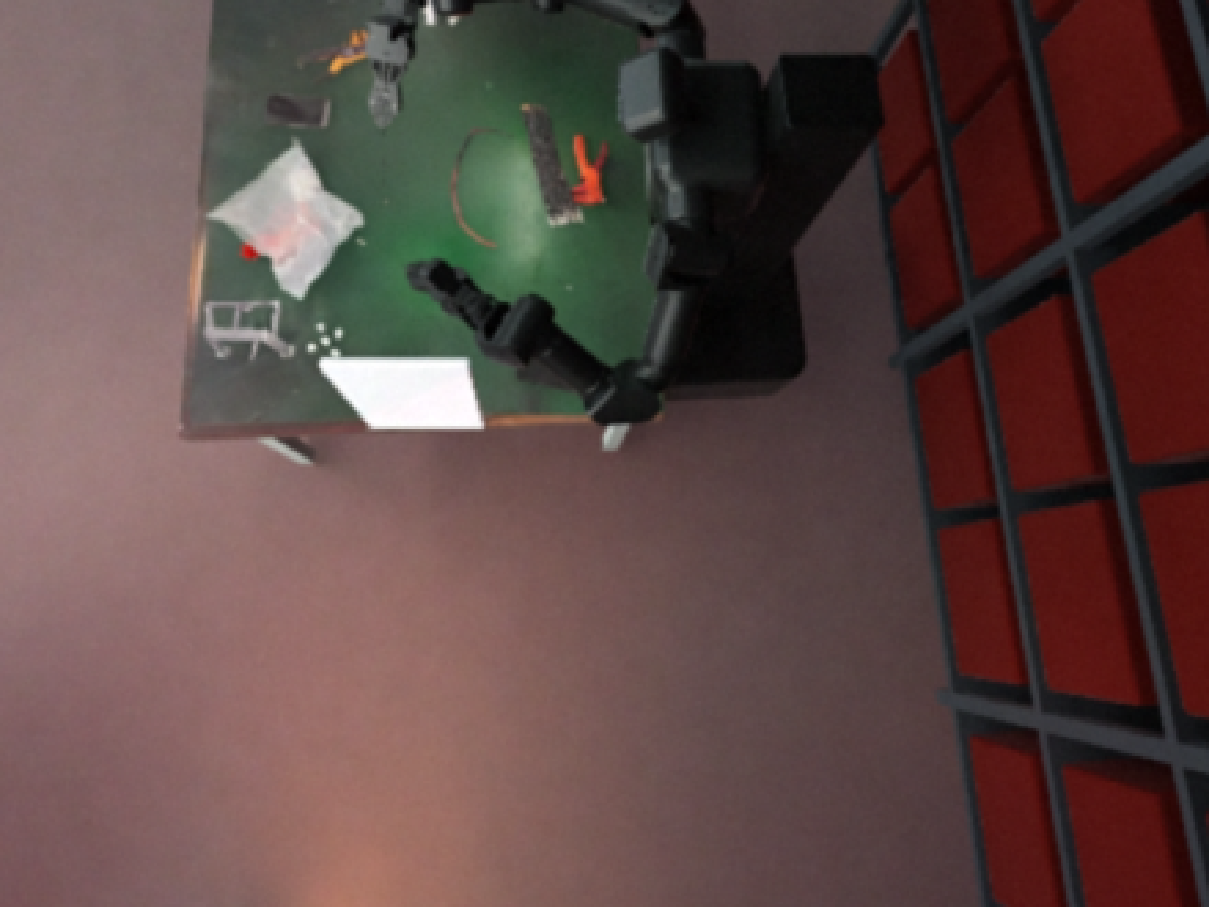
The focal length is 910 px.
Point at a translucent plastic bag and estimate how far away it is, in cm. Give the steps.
Position in the image: (287, 232)
Edges: (251, 257), (326, 192)
Apparent size = √((326 - 251)² + (257 - 192)²) = 99 px
True size ≈ 21.1 cm
Depth = focal length × true size / apparent size = 910 × 21.1 / 99 = 193.9 cm
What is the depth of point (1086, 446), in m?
1.909
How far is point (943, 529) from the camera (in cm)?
258.2
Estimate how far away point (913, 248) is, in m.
2.722
